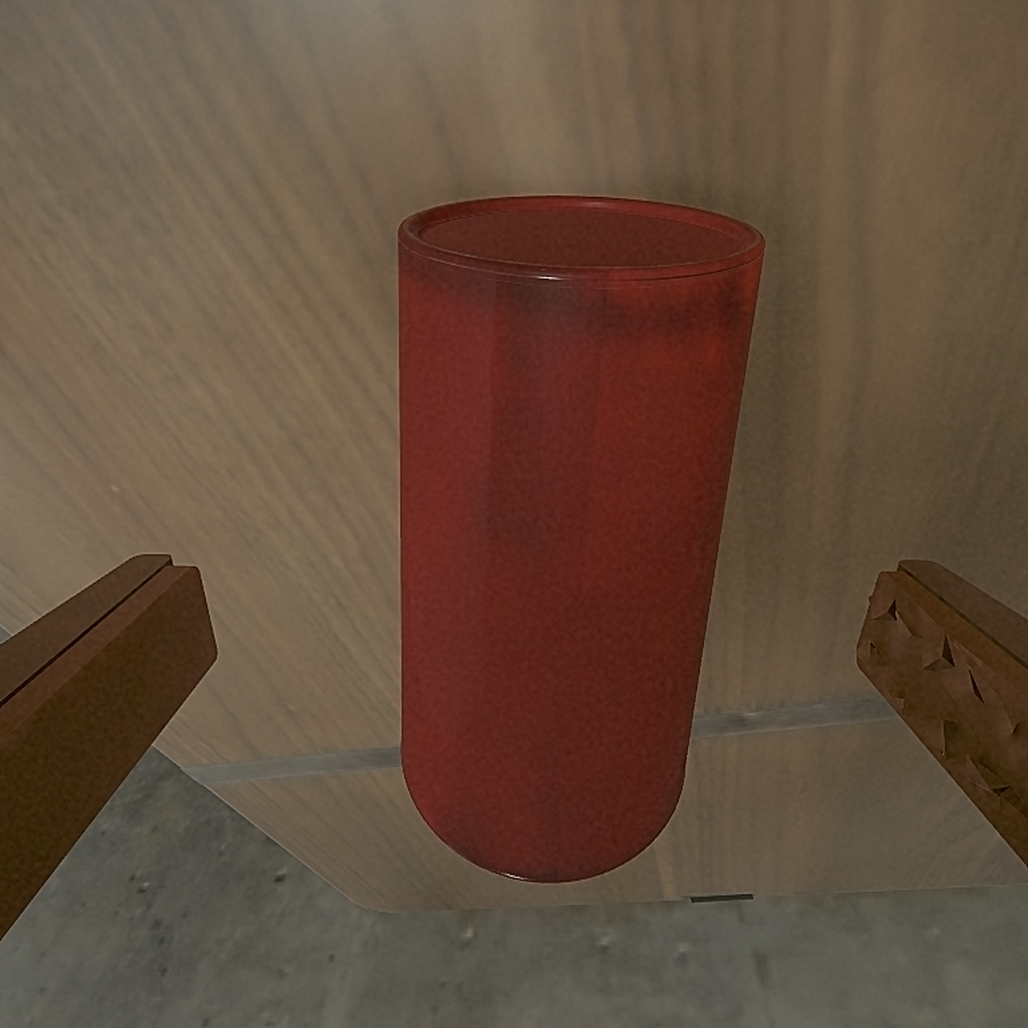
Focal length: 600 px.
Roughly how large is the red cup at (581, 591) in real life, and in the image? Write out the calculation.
Actual span: about 14.5 cm
Endpoints: (581, 195), (581, 879)
Span in pixels = 879 - 195 = 684 px
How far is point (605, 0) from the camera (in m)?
0.097
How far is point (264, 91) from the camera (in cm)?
10.7
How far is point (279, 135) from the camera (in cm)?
11.1
